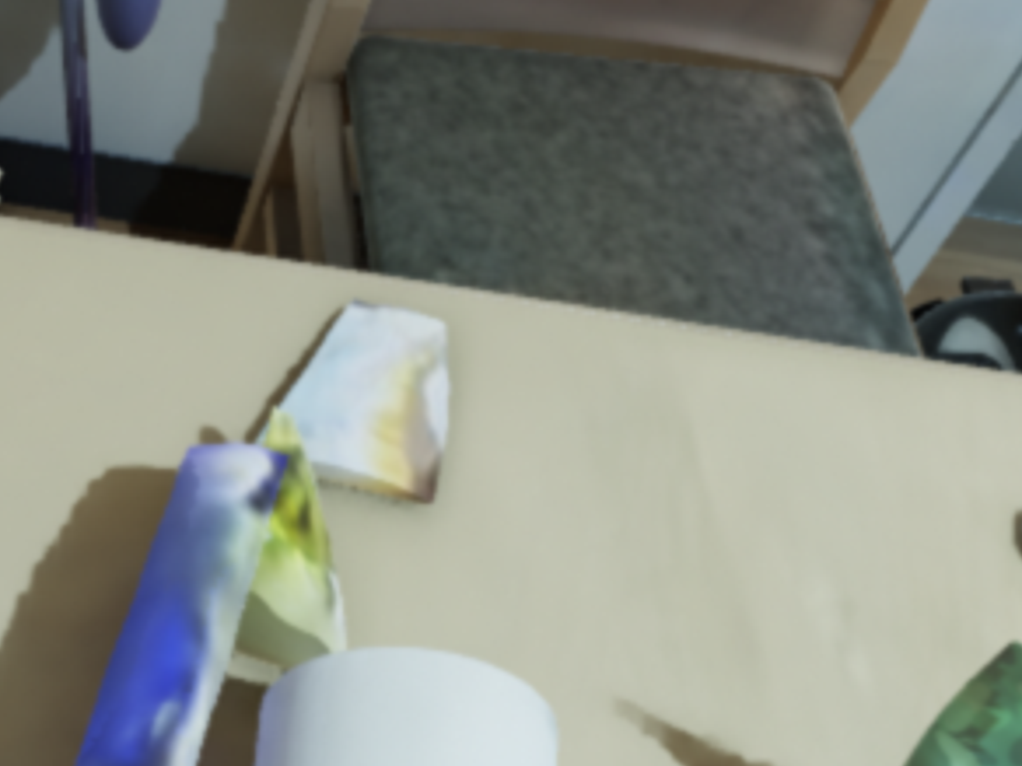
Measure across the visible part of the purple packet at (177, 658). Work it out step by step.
True size ≈ 4.0 cm
Edges: (119, 640), (223, 673)
Size in pixels = √((223 − 119)² + (673 − 640)²) = 109 px
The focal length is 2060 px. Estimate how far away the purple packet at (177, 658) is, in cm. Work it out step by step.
Distance = focal length × true size / size in pixels = 2060 × 4.0 / 109 = 75.6 cm
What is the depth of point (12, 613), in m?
0.840
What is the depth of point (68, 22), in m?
1.567
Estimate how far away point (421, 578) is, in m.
0.889
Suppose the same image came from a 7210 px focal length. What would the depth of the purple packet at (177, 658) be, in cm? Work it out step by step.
Distance = focal length × true size / size in pixels = 7210 × 4.0 / 109 = 264.6 cm
